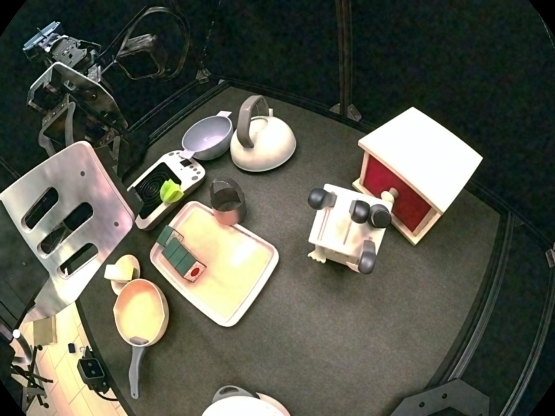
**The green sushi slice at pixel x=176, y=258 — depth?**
12.7in.

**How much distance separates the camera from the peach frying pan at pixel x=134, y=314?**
12.6in.

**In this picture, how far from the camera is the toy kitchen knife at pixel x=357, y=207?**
6.4in.

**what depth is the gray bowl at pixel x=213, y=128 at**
20.2in.

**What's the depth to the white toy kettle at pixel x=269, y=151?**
15.6in.

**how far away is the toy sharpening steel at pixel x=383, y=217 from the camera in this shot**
6.0in.

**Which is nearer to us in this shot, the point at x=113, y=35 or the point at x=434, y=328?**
The point at x=434, y=328.

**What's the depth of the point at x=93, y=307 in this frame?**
13.3in.

